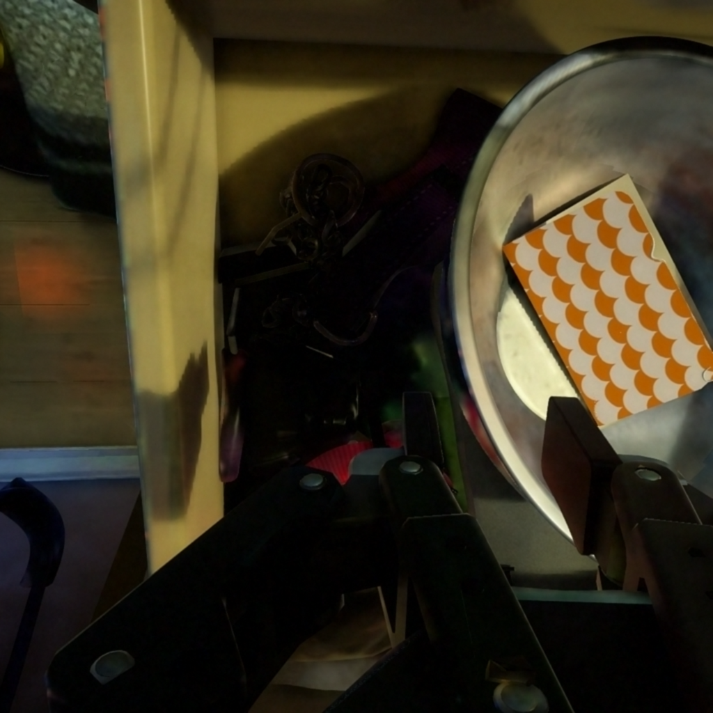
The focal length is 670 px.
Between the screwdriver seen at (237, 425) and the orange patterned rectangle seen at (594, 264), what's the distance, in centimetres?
approximately 17.5 centimetres
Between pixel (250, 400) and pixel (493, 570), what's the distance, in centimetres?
approximately 24.0 centimetres
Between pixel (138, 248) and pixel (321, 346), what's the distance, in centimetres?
approximately 18.7 centimetres
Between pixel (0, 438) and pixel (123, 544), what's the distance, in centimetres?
approximately 101.9 centimetres
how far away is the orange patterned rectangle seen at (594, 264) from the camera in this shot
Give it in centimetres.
approximately 27.2 centimetres
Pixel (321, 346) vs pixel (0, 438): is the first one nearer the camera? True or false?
true
